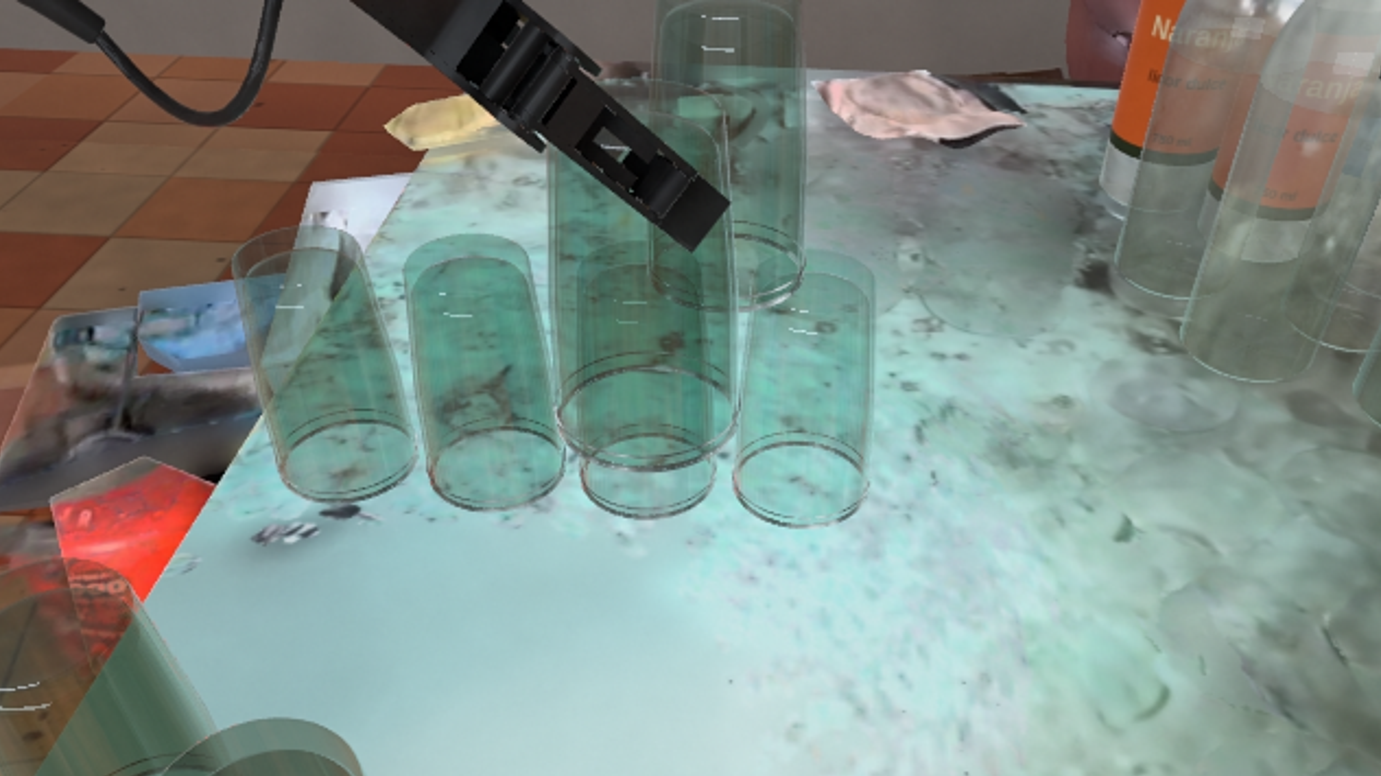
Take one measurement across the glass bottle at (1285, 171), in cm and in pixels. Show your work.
True size: about 7.0 cm
Edges: (1236, 152), (1376, 208)
Apparent size = sqrt((1376 - 1236)^2 + (208 - 152)^2) = 151 px
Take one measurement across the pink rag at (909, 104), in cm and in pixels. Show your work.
True size: about 15.6 cm
Edges: (819, 92), (1022, 121)
Apparent size = sqrt((1022 - 819)^2 + (121 - 92)^2) = 205 px
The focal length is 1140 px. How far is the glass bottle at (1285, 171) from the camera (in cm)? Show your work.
Distance = focal length * true size / apparent size = 1140 * 7.0 / 151 = 52.8 cm
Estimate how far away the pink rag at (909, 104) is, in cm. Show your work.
Distance = focal length * true size / apparent size = 1140 * 15.6 / 205 = 86.8 cm
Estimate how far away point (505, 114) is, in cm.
26.9
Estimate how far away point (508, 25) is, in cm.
29.3
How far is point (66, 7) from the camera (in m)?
0.246
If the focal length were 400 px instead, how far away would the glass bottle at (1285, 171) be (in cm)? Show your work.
Distance = focal length * true size / apparent size = 400 * 7.0 / 151 = 18.5 cm
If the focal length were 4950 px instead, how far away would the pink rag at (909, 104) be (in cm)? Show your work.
Distance = focal length * true size / apparent size = 4950 * 15.6 / 205 = 376.7 cm
